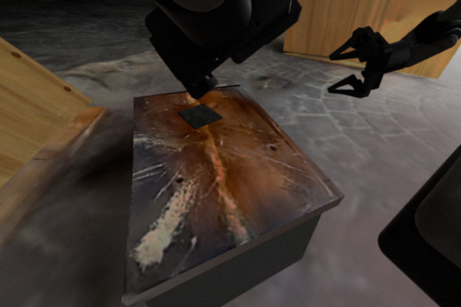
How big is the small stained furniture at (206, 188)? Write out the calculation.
True size: about 25.1 cm
Edge pixels: (125, 264), (276, 123)
Size in the image = sqrt((276 - 125)^2 + (264 - 123)^2) = 207 px
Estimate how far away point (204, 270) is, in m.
0.161
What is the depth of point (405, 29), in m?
1.113
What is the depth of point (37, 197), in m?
0.387
